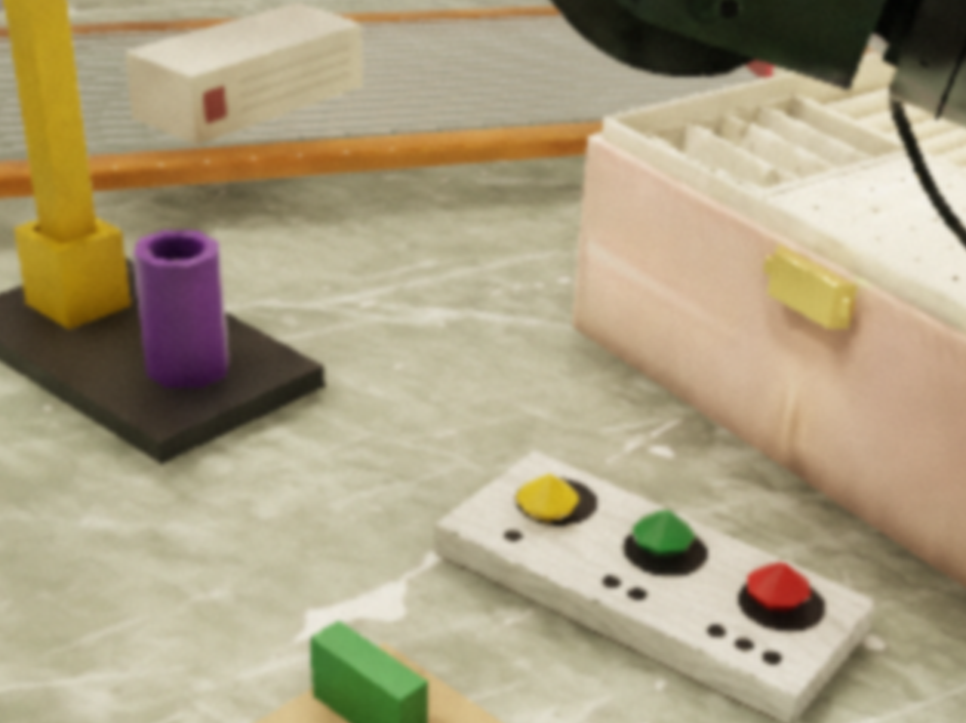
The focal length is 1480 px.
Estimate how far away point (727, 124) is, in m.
0.56
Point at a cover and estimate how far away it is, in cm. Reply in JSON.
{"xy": [364, 703], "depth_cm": 37.8}
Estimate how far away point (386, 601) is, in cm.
43.4
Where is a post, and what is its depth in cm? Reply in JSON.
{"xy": [44, 130], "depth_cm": 49.0}
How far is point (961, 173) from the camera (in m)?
0.54
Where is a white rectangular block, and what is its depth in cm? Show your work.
Pixel: (592, 586)
Opposite edges: (467, 501), (839, 666)
Size in pixels = sqrt((839 - 467)^2 + (666 - 501)^2) = 407 px
Physical size: about 12.6 cm
Depth = focal length * physical size / size in pixels = 1480 * 12.6 / 407 = 45.8 cm
